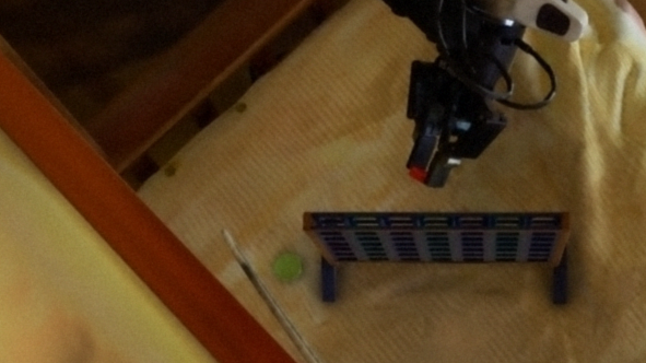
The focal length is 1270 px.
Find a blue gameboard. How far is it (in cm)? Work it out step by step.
Location: (432, 241)
Opposite edges: (321, 258), (567, 258)
Apparent size = 567 - 321 = 246 px
True size ≈ 26.9 cm
Distance = focal length × true size / apparent size = 1270 × 26.9 / 246 = 138.9 cm
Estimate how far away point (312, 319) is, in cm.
147.6
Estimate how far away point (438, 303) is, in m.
1.452
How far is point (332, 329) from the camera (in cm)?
147.6
